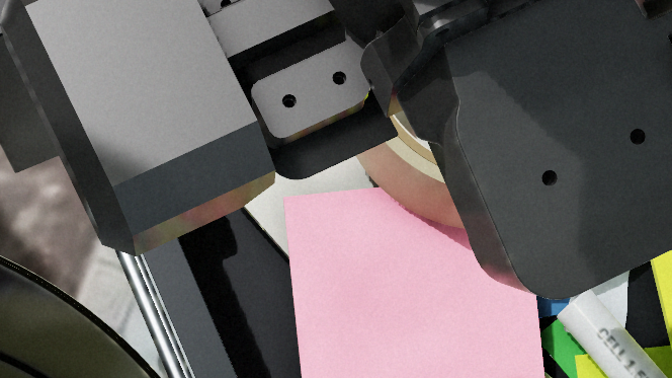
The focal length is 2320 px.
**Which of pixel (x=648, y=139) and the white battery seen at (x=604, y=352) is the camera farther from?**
white battery seen at (x=604, y=352)

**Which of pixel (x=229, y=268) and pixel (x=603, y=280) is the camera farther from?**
pixel (x=229, y=268)

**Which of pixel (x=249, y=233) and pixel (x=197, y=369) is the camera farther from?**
pixel (x=249, y=233)

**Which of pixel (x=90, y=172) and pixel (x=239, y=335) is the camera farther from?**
pixel (x=239, y=335)

